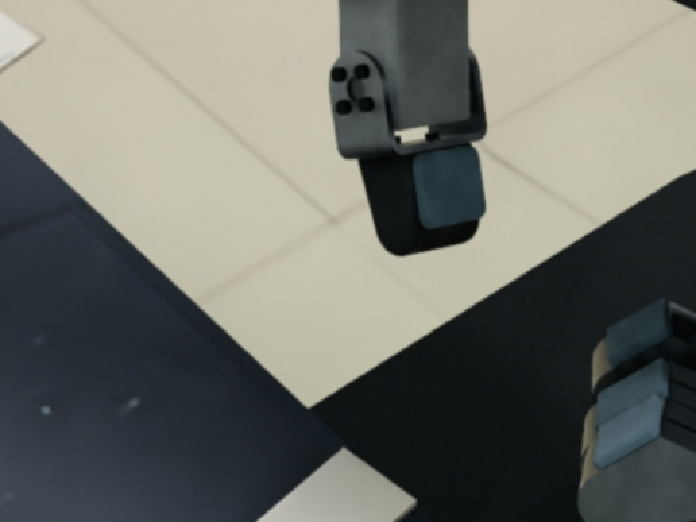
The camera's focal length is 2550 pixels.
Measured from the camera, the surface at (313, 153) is 1.9 m away.
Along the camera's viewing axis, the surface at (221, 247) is 1.8 m out.
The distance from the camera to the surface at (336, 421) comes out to 1.2 m.
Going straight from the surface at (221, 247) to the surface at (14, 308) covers 1.1 m.
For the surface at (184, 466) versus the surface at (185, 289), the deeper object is the surface at (185, 289).
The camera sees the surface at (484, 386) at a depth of 1.2 m.
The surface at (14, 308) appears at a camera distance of 0.7 m.
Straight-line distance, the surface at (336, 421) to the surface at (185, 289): 0.6 m.
